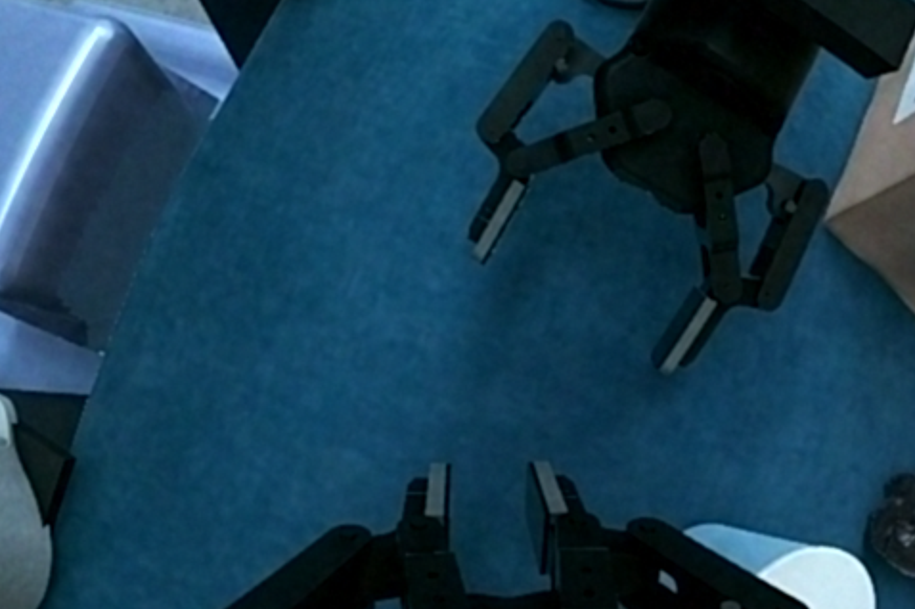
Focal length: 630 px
[request] For alignment with the surface at (885,209), how much vertical motion in the tool frame does the gripper need? Tell me briefly.
[reply] Roughly 9.1 centimetres up.
[request] Determine whether the surface at (730,77) is within 10 centimetres of the end-effector fingertips. Answer yes or no.
[reply] No
[request] So is the surface at (885,209) left of the fingers, or right of them? Tell me briefly.
[reply] Going by the photo, right.
